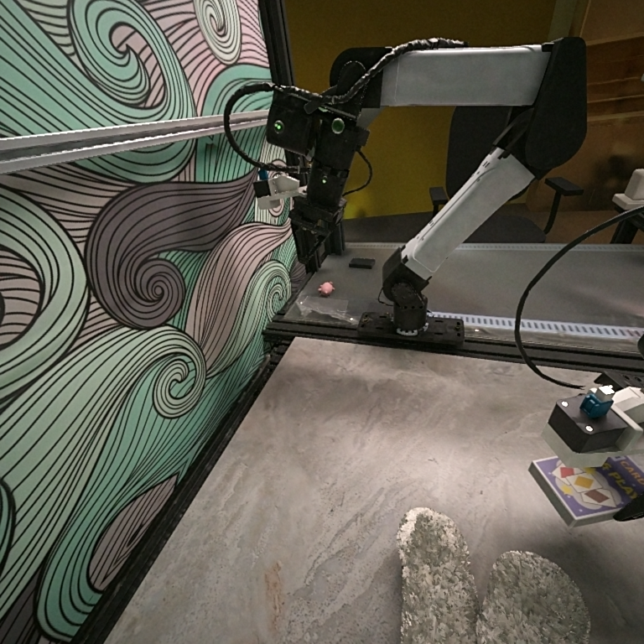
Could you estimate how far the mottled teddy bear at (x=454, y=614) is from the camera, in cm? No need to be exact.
24cm
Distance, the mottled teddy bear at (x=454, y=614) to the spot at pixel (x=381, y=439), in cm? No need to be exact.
21cm
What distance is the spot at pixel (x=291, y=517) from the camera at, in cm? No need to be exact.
37cm
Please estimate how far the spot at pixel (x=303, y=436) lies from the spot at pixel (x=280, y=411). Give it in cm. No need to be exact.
7cm
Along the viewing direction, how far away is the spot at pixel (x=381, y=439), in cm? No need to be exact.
44cm
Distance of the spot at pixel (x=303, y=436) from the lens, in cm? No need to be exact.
46cm
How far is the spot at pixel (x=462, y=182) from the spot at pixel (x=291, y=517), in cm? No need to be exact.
194cm
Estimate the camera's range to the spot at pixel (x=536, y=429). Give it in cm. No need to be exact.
42cm
